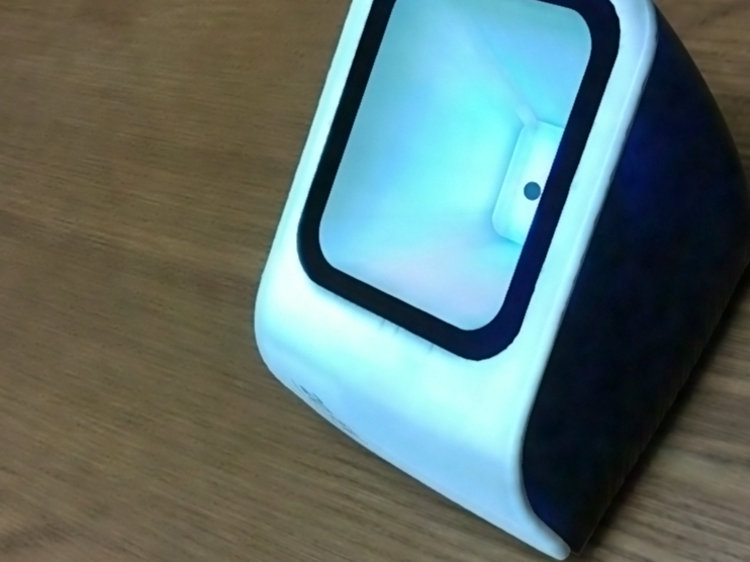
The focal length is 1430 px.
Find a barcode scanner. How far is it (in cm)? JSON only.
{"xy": [552, 272], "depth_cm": 29.2}
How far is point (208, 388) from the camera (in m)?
0.427
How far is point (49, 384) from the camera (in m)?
0.465
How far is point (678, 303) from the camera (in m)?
0.322
